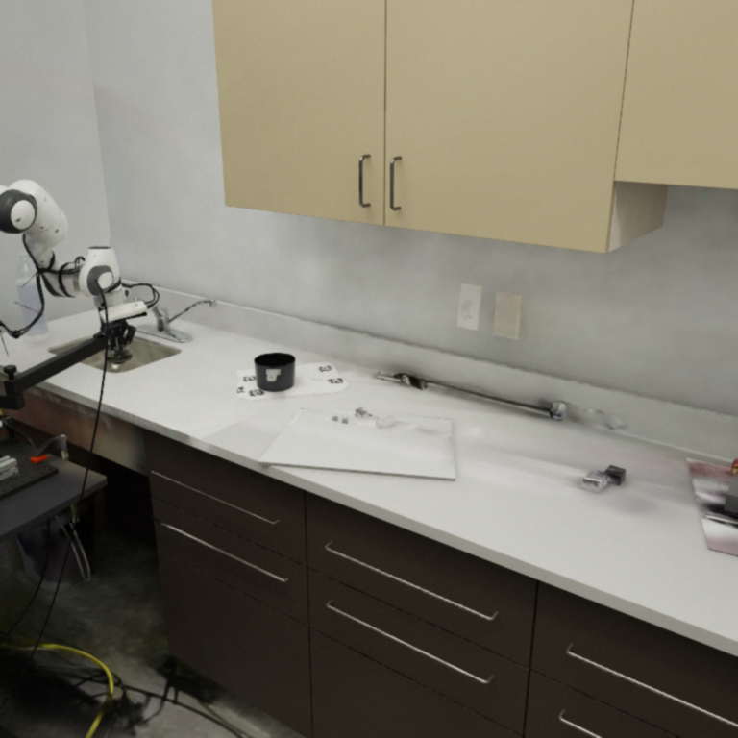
Q: I'd like to know how much farther the spot at pixel <186, 350> is than the white board located at <390, 441> from where the camera is. I need it in feet.
A: ~2.1 feet
Q: Which one is farther, camera-wise: the spot at pixel <442, 620> or the black pot located at <276, 370>?
A: the black pot located at <276, 370>
Q: depth of the white paper sheet located at <311, 373>
I need it in feet.
A: ~7.2 feet
